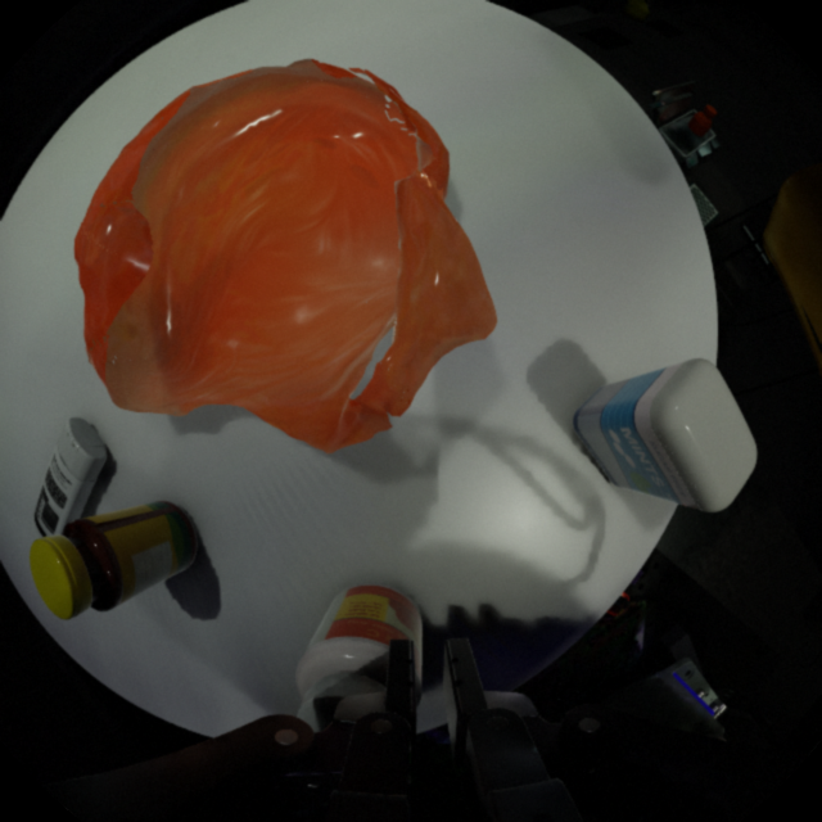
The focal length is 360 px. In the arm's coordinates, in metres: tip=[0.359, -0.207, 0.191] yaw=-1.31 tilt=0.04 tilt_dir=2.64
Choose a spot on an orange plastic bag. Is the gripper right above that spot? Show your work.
Orange plastic bag: at (369, 227)
Where the gripper would land: (426, 562)
Error right in the picture ≈ -0.035 m
Error up in the picture ≈ 0.201 m
Picture right, in the arm's axes = (cos(yaw), sin(yaw)) = (cos(-1.31), sin(-1.31)) = (0.258, -0.966)
Picture up, in the arm's axes = (-sin(yaw), cos(yaw)) = (0.966, 0.258)
Move = error right · picture right + error up · picture up = -0.035 · (0.258, -0.966) + 0.201 · (0.966, 0.258) = (0.185, 0.086) m
Target = tip + move = (0.359, -0.207) + (0.185, 0.086) = (0.544, -0.121) m
Length of the move = √(0.185² + 0.086²) = 0.204 m
Lined up (within 0.02 m)? 0.204 ≥ 0.02, so no
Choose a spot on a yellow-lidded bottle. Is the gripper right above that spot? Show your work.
Yellow-lidded bottle: at (147, 533)
Where the gripper would land: (426, 562)
Error right in the picture ≈ -0.152 m
Error up in the picture ≈ 0.016 m
Picture right, in the arm's axes = (cos(yaw), sin(yaw)) = (cos(-1.31), sin(-1.31)) = (0.258, -0.966)
Picture up, in the arm's axes = (-sin(yaw), cos(yaw)) = (0.966, 0.258)
Move = error right · picture right + error up · picture up = -0.152 · (0.258, -0.966) + 0.016 · (0.966, 0.258) = (-0.024, 0.151) m
Target = tip + move = (0.359, -0.207) + (-0.024, 0.151) = (0.335, -0.056) m
Length of the move = √((-0.024)² + 0.151²) = 0.153 m
Lined up (within 0.02 m)? 0.153 ≥ 0.02, so no
